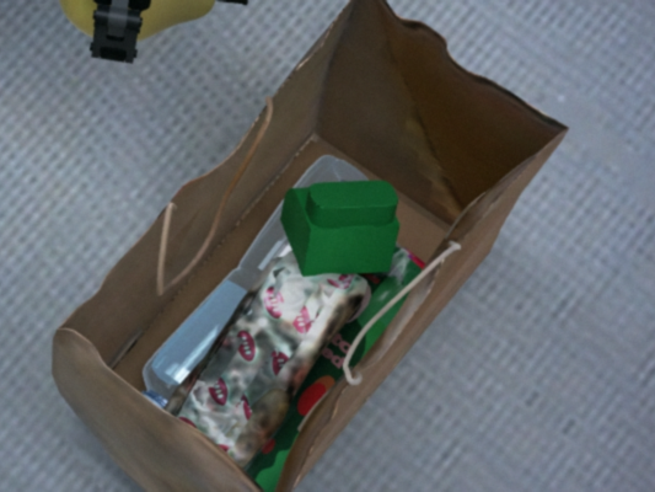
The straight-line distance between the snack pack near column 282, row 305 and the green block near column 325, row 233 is 0.06 m.
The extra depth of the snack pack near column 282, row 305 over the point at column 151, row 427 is 0.16 m.
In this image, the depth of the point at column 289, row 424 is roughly 1.18 m.
